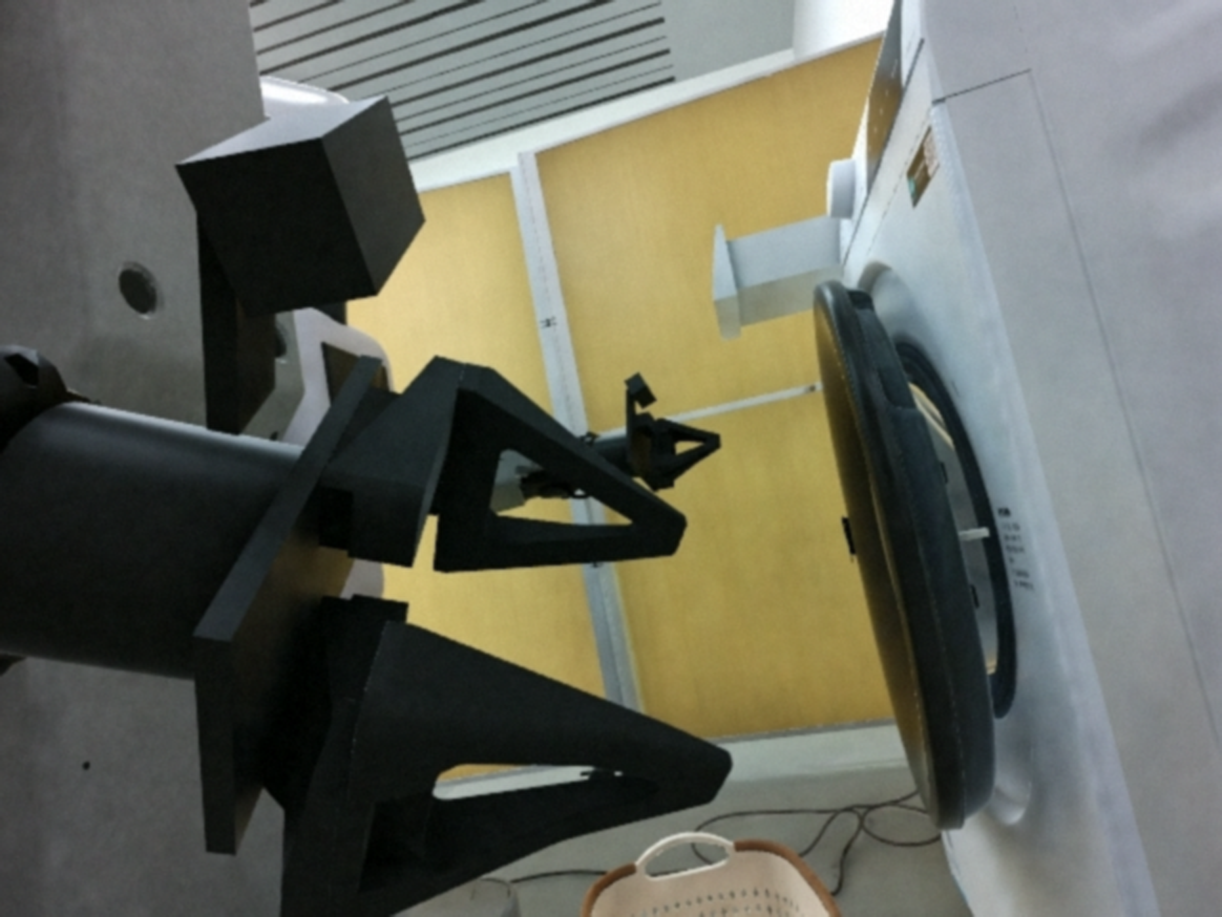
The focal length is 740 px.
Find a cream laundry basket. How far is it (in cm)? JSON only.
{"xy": [808, 893], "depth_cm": 72.8}
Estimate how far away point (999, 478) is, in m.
0.41
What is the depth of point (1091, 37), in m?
0.39
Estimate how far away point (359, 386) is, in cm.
18.8
